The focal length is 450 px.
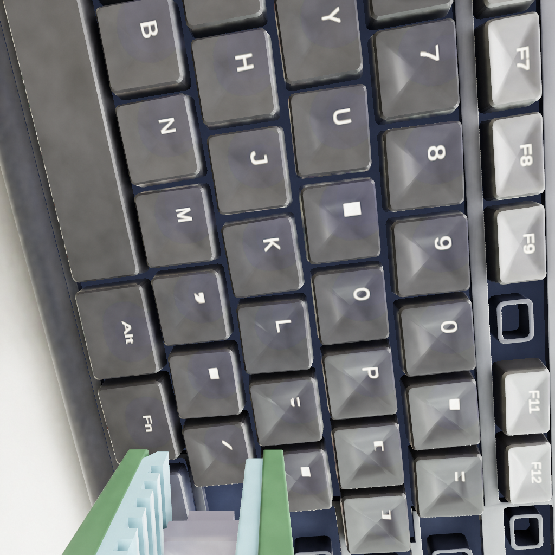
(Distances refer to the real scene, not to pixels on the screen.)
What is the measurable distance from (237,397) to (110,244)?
1.86 inches

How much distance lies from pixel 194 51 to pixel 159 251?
0.043 m

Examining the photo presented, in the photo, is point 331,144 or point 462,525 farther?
point 462,525

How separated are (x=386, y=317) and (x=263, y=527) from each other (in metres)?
0.054

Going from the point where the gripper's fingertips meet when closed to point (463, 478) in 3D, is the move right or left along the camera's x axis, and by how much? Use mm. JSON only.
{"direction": "right", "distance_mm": 58}

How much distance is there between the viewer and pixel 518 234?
0.322ft

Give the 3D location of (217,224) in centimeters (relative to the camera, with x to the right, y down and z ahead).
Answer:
(-1.5, -1.3, 11.2)

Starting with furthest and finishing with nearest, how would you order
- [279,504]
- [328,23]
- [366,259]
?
[366,259] > [328,23] > [279,504]

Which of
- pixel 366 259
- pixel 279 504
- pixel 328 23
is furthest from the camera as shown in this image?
pixel 366 259

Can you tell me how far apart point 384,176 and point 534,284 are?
0.048 metres

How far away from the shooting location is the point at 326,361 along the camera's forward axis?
0.106 metres

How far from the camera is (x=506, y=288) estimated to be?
0.362 feet

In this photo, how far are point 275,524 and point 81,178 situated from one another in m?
0.082

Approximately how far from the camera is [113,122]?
0.101 m

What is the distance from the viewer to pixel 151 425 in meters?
0.113

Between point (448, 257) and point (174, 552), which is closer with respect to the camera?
point (174, 552)

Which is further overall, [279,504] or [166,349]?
[166,349]

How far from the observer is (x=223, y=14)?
0.091m

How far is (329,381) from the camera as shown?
10.7cm

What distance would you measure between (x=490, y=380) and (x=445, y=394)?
13mm

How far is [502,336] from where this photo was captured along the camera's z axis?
0.352 feet

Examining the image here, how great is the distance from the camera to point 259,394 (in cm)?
10.9

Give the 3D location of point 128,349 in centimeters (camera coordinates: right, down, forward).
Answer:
(-3.6, 1.8, 10.9)

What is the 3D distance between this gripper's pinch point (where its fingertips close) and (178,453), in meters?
0.035

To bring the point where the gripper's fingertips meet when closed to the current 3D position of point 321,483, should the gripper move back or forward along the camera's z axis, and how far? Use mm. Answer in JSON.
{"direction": "forward", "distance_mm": 30}

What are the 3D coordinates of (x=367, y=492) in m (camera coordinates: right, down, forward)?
(0.023, 0.055, 0.113)

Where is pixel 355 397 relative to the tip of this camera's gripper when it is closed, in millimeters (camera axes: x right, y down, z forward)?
(32, -14, 25)
